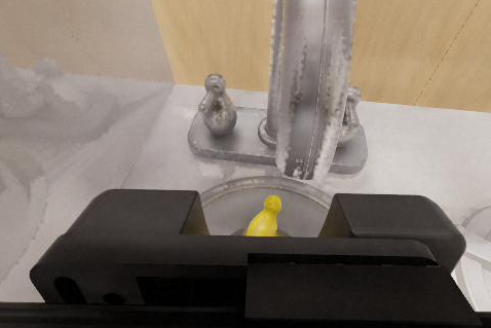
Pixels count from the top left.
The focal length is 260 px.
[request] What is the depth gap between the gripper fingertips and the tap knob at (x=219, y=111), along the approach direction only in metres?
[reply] 0.077 meters
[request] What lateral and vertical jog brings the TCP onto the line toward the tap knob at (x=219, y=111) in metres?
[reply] 0.031 meters to the left and 0.046 meters up
